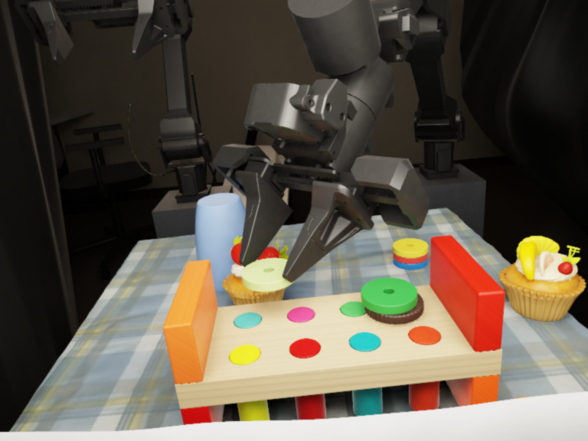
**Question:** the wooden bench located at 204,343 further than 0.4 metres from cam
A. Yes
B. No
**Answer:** B

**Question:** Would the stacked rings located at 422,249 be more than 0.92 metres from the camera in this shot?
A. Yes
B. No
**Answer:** B

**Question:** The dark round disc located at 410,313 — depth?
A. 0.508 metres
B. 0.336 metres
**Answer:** B

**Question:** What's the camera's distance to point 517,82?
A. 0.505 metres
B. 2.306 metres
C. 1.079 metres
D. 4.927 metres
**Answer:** C

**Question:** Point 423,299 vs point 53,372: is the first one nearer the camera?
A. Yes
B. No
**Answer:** A

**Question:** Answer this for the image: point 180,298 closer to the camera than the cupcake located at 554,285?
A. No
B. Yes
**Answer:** B

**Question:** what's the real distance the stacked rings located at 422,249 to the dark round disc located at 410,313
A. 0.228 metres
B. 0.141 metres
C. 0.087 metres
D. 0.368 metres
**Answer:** A

